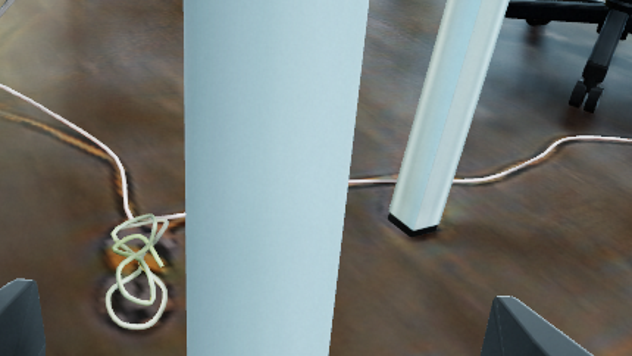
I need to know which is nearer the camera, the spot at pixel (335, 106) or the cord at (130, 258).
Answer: spot at pixel (335, 106)
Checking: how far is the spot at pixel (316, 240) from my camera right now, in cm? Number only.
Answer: 7.9
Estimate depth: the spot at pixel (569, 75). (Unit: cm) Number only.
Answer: 183.5
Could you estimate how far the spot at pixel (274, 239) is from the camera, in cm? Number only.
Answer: 7.6
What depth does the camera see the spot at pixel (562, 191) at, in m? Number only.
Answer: 1.256
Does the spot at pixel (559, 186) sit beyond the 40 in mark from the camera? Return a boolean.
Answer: true
